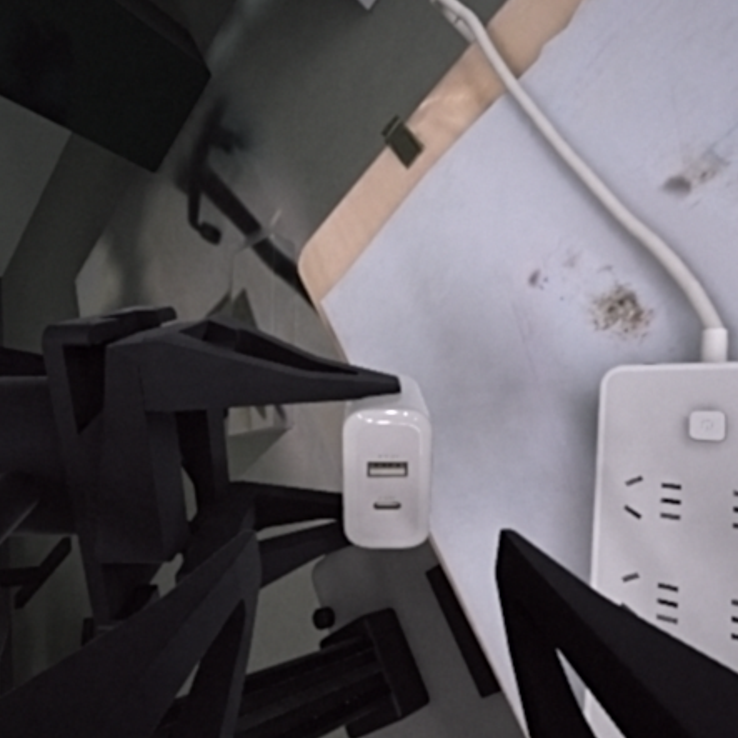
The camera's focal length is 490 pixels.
Not the length, the width: how wide is the white wall charger at 400,443? Tell me briefly. Answer: About 2.8 cm.
Measure the white wall charger at 400,443 for me, longest side. Tell me briefly. Answer: I'd say 4.9 cm.
In this image, which is closer: the white wall charger at 400,443 or the white power cord at 462,17? Tell me briefly. Answer: the white wall charger
